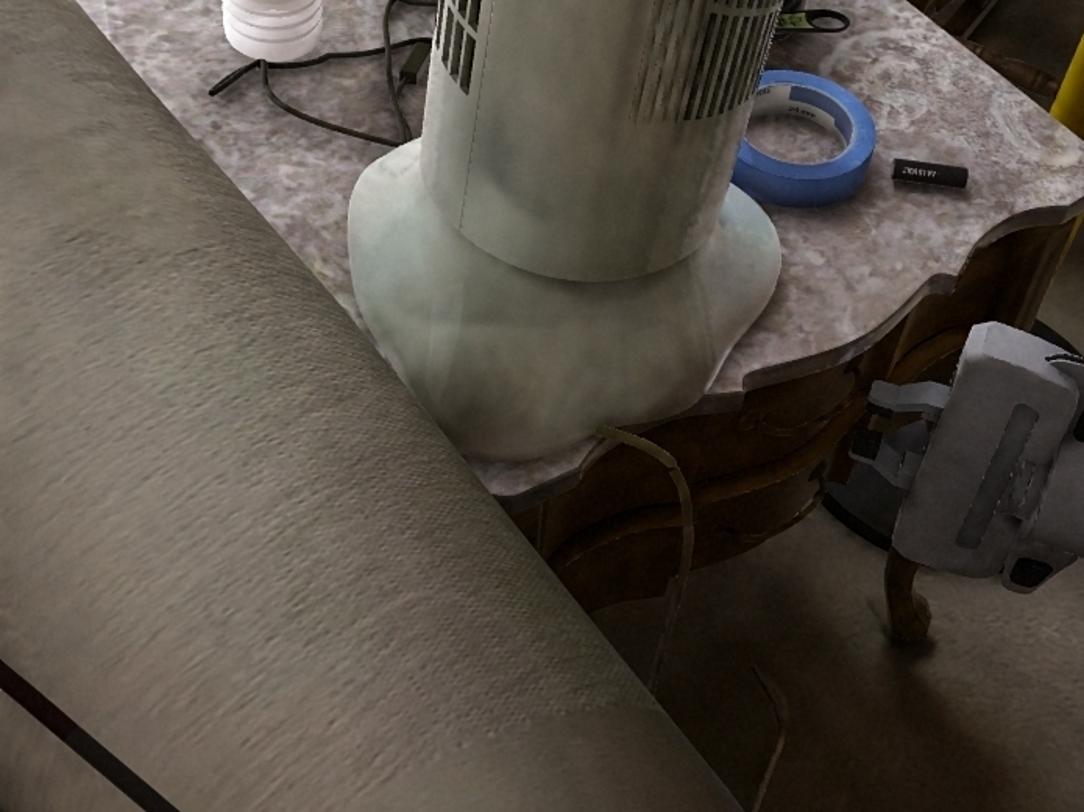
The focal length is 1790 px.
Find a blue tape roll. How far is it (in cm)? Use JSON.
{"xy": [861, 130], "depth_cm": 117.2}
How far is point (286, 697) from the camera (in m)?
0.745
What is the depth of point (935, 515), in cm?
118.8
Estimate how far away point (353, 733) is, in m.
0.737
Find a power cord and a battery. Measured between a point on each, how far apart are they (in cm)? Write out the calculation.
Power cord: at (423, 56), depth ≈ 119.4 cm
Battery: at (914, 173), depth ≈ 117.3 cm
Difference in the image plane ≈ 33.4 cm
Depth difference = 119.4 - 117.3 = 2.1 cm
Straight-line distance = sqrt(difference in the image plane^2 + depth difference^2) = sqrt(33.4^2 + 2.1^2) = 33.5 cm
